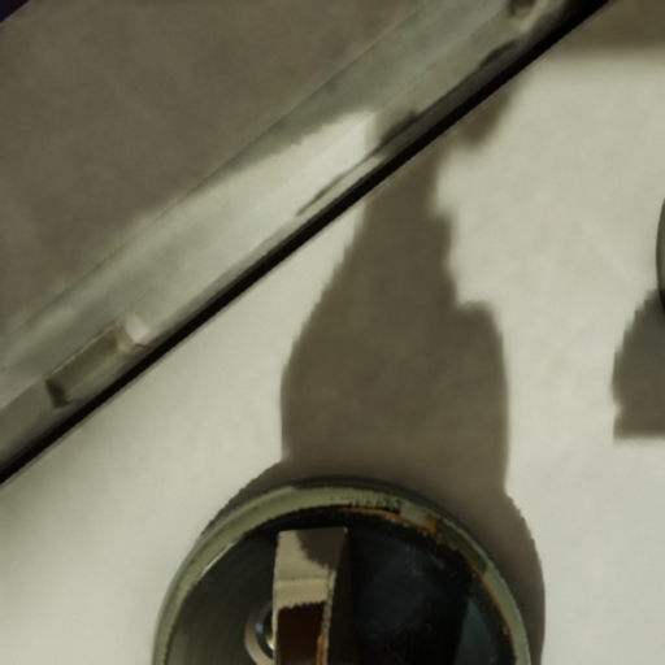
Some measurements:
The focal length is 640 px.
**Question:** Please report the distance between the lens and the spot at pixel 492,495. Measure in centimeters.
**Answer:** 10.9 centimeters

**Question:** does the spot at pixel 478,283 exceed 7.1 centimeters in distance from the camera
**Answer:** Yes

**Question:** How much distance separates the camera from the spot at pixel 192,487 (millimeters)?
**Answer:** 109 millimeters

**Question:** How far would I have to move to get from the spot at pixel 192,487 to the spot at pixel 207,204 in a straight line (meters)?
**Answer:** 0.048 meters

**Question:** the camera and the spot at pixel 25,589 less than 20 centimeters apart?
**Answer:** Yes

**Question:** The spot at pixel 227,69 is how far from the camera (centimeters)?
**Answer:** 9.3 centimeters

